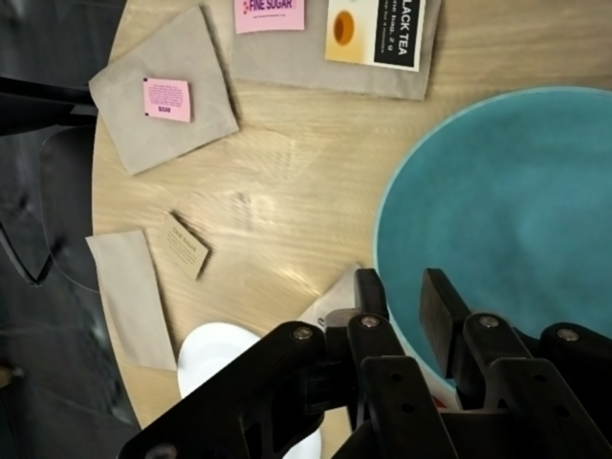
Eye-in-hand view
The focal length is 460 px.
1. How far laterally do the gripper fingers have to travel to be aligned with the small tan packet at (191, 262)? Reply in plain English.
About 14.9 centimetres to the left, I think.
2. From the wrist cam's point of view, where is the pink paper sugar packet at (172, 98) relative to the gripper's aim, horizontally and vertically? Reply in plain English.
15.4 centimetres to the left and 5.4 centimetres up to line up with the pink paper sugar packet at (172, 98).
3. displacement to point (561, 142), fingertip origin, gripper axes
Reply in plain English.
Travel 10.6 centimetres to the right, 3.9 centimetres up and 10.2 centimetres forward.
